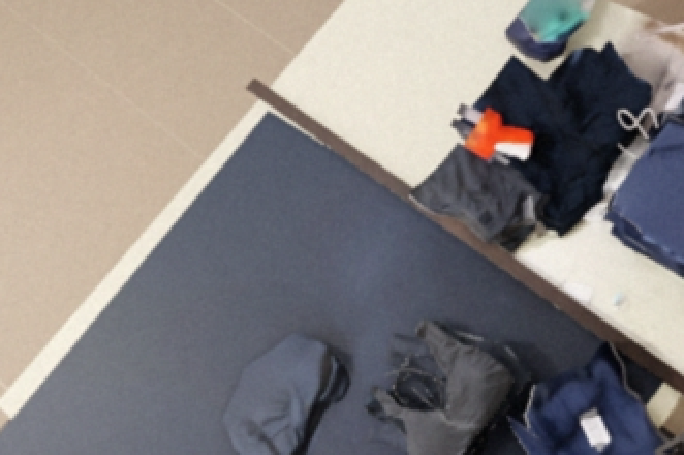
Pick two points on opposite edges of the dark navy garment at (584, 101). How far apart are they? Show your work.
True size ≈ 36.4 cm
Edges: (514, 168), (626, 62)
Size in pixels = sqrt((626 - 514)^2 + (168 - 62)^2) = 154 px
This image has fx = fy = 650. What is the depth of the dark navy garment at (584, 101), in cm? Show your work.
Depth = focal length * true size / size in pixels = 650 * 36.4 / 154 = 153.6 cm
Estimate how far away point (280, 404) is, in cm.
144.3
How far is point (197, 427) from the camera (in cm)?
150.0
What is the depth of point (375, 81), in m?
1.673
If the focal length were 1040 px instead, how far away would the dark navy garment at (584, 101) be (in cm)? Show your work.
Depth = focal length * true size / size in pixels = 1040 * 36.4 / 154 = 245.8 cm
